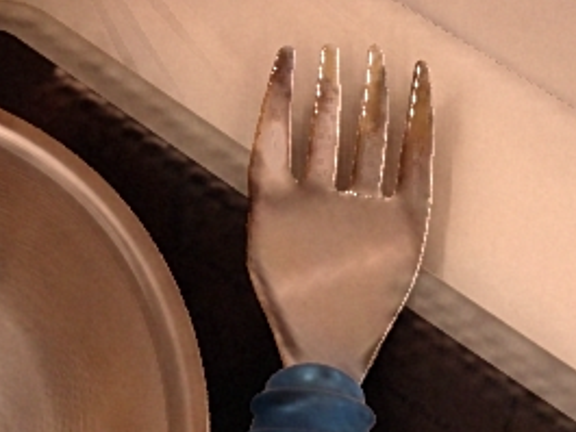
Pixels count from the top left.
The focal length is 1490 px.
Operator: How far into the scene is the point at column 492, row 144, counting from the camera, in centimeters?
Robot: It's roughly 21.6cm from the lens.
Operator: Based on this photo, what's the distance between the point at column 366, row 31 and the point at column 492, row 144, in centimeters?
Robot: I'd say 2.7cm.
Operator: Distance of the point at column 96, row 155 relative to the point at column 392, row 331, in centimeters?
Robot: They're about 4.9cm apart.
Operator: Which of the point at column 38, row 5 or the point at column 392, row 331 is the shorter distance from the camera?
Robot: The point at column 392, row 331.
